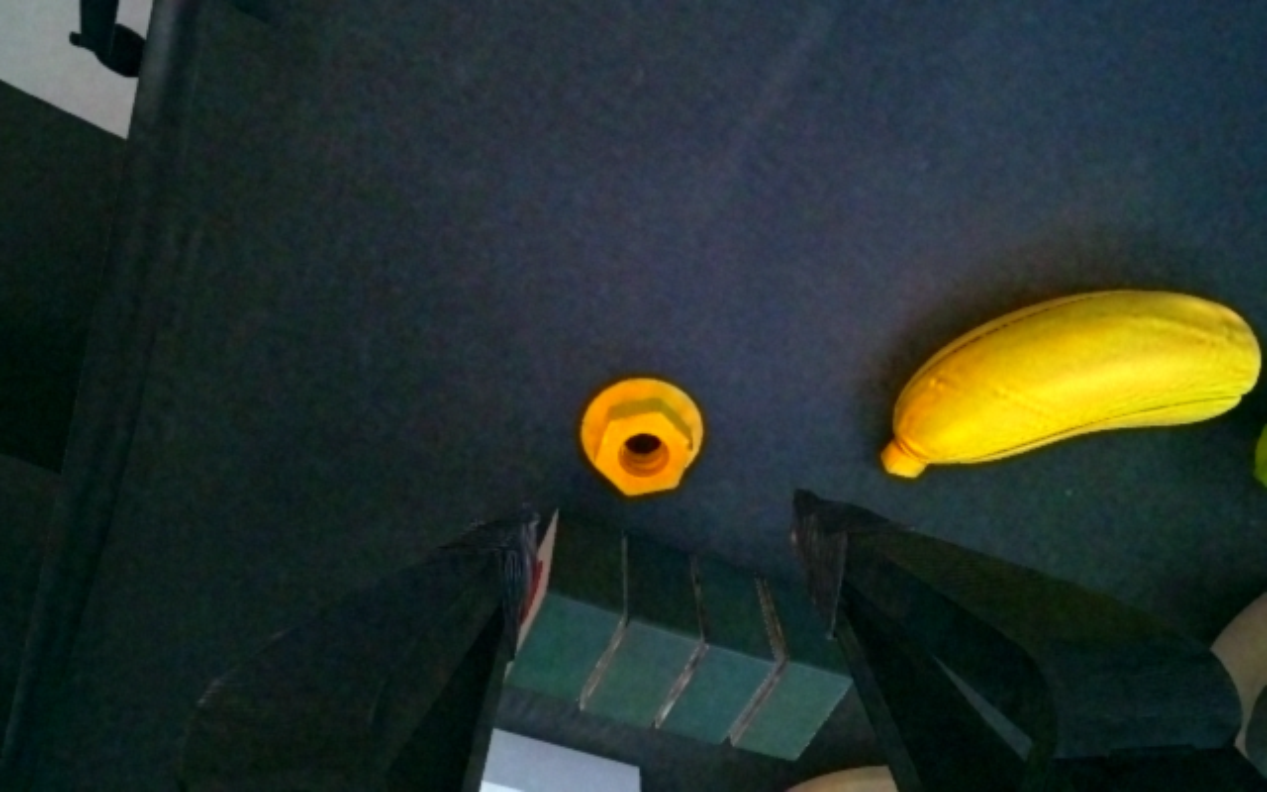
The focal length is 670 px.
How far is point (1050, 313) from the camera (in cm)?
15.8
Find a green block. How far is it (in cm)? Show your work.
Location: (699, 715)
Opposite edges: (704, 740), (742, 568)
Size in the image = √((742 - 704)² + (740 - 568)²) = 176 px
Physical size ≈ 5.0 cm
Distance = focal length × physical size / size in the image = 670 × 5.0 / 176 = 19.0 cm
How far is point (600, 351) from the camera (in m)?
0.180
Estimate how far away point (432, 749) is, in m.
0.104
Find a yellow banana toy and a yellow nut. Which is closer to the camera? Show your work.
Yellow banana toy: at (967, 406), depth ≈ 15.9 cm
Yellow nut: at (668, 408), depth ≈ 18.1 cm
Comparison: 15.9 < 18.1
Answer: yellow banana toy
